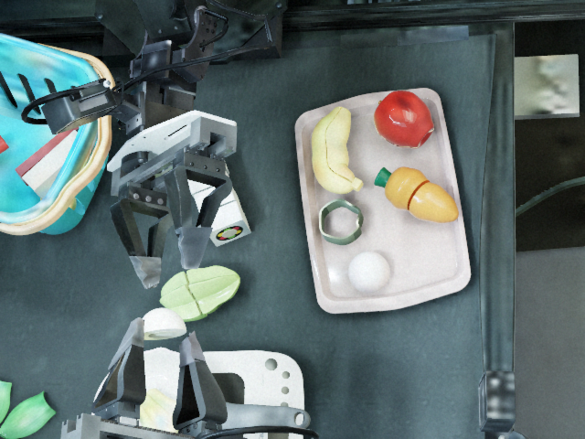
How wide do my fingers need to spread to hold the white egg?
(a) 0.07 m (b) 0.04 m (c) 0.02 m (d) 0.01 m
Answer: b
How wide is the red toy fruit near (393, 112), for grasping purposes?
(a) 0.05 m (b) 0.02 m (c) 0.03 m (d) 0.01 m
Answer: a
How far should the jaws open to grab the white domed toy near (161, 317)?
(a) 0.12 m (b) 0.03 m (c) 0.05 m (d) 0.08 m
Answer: b
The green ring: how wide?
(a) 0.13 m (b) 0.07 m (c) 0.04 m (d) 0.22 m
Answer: c
